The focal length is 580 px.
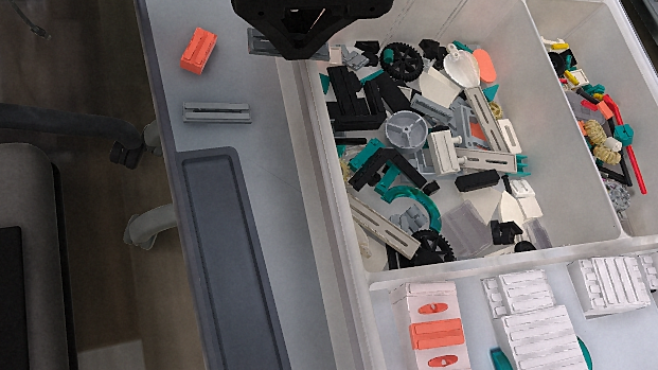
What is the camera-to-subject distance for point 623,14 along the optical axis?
0.482 meters

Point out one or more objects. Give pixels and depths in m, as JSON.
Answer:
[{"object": "translucent grey slab", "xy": [476, 235], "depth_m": 0.416}]

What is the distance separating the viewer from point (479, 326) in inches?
13.37

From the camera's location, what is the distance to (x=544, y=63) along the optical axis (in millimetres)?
435

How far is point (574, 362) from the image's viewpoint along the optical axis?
34.0 centimetres

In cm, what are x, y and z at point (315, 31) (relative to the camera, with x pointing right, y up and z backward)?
(-0.7, 8.1, -30.2)

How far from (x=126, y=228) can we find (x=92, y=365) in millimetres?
209

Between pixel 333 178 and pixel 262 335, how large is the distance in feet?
0.375

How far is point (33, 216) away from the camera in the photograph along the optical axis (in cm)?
76.9

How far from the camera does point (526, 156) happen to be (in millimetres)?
460

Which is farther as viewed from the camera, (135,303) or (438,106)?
(135,303)

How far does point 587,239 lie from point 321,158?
0.211 meters

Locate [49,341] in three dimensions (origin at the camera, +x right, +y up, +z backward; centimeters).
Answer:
(-33.7, -18.8, -72.0)

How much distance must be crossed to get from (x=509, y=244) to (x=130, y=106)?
85.2 centimetres

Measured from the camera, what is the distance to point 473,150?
0.443m

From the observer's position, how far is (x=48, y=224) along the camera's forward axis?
783 millimetres

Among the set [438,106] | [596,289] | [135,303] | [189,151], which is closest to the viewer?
[596,289]

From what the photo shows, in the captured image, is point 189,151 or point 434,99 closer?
point 189,151
